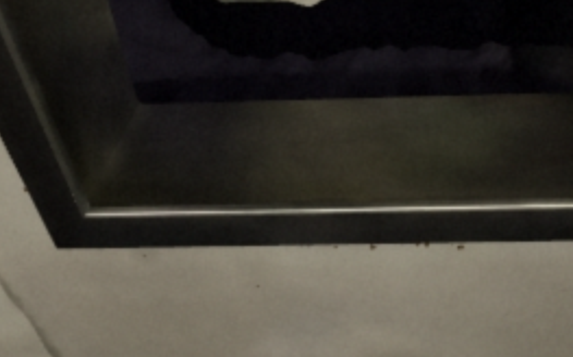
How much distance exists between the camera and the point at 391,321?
24.8cm

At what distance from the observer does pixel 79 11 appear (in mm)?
231

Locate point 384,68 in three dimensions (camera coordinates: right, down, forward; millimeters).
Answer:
(80, -84, 475)

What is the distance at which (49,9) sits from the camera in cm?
20.9

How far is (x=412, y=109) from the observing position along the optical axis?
0.849 ft

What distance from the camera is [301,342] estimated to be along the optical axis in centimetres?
26.2

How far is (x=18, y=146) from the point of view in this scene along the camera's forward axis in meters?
0.207

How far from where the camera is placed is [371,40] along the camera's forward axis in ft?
1.601

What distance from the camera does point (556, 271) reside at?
0.729 ft

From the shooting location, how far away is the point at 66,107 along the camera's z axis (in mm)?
216

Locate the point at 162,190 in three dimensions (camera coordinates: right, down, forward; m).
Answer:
(-0.046, 0.006, 0.227)
